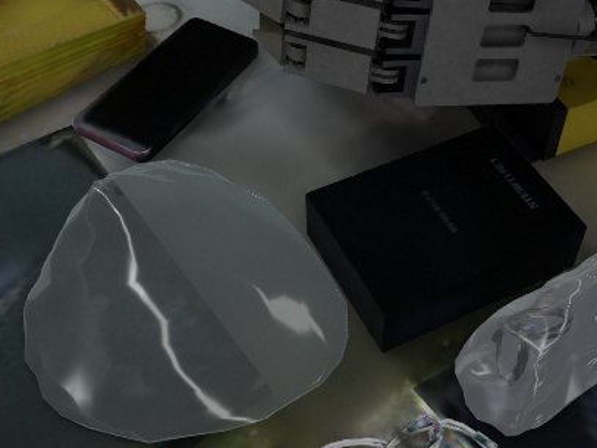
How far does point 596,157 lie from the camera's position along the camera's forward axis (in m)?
0.712

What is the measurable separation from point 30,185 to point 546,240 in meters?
0.393

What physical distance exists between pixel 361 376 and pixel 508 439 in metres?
0.108

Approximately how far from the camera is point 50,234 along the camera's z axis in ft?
2.079

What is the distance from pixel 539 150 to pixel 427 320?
213 millimetres

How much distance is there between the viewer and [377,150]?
2.384ft

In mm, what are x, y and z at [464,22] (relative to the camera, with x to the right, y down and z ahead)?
(106, -129, 534)

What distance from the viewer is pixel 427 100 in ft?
1.835

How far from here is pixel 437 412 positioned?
565mm

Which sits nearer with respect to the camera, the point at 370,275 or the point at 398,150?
the point at 370,275

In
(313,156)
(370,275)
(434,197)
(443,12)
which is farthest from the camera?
(313,156)

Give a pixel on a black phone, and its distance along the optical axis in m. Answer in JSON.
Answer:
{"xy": [181, 94], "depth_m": 0.761}

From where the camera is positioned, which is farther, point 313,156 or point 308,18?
point 313,156

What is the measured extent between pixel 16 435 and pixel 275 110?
361 millimetres

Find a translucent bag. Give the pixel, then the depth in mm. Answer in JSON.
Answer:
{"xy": [194, 298], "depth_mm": 549}

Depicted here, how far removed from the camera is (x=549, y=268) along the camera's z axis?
617 mm

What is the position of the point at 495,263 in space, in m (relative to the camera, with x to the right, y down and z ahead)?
(0.138, 0.028, 0.580)

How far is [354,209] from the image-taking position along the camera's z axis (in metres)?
0.617

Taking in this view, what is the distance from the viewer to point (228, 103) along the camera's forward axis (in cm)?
77.1
